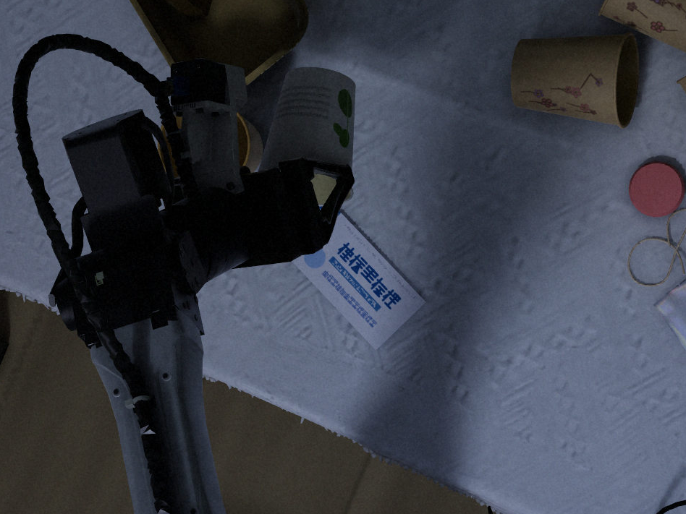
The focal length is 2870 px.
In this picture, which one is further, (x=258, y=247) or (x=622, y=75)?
(x=622, y=75)

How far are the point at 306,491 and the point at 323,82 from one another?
98.5 centimetres

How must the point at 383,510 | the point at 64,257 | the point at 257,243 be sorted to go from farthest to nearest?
1. the point at 383,510
2. the point at 257,243
3. the point at 64,257

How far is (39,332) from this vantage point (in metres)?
3.012

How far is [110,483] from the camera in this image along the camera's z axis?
9.800 feet

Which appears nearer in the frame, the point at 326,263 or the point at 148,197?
the point at 148,197

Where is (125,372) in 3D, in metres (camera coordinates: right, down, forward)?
(-0.134, 0.071, 1.763)

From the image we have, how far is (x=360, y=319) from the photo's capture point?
7.157 feet

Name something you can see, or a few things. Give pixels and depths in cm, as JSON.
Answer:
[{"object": "pink round disc", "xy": [656, 180], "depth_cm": 213.7}, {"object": "brown printed paper cup", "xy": [598, 82], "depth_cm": 209.3}]

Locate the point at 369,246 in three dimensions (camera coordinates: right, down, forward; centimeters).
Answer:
(2.0, -0.8, 218.3)

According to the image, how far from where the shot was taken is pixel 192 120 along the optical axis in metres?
1.943

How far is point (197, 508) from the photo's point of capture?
5.694 feet

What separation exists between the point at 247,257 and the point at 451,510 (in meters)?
1.009

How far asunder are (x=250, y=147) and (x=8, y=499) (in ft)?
3.199

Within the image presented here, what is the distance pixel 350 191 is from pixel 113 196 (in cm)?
23.0

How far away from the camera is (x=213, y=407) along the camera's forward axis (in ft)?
9.744

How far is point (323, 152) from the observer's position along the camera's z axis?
2.009 meters

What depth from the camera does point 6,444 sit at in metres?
3.012
